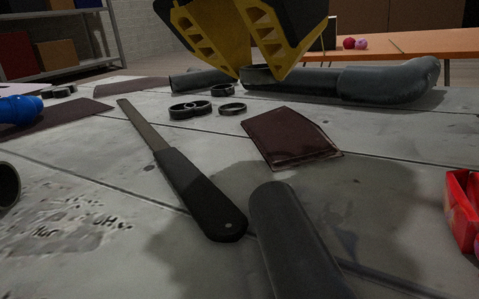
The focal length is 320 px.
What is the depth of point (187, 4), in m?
0.172
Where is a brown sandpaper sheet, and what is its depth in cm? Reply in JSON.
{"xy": [144, 81], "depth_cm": 52.7}
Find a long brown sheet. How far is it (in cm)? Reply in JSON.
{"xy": [58, 113], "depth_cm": 38.9}
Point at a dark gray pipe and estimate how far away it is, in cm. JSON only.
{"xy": [274, 226], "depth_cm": 11.7}
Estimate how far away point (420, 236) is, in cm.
13.5
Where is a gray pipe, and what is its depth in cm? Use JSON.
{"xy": [392, 79], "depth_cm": 27.0}
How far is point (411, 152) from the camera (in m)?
0.204
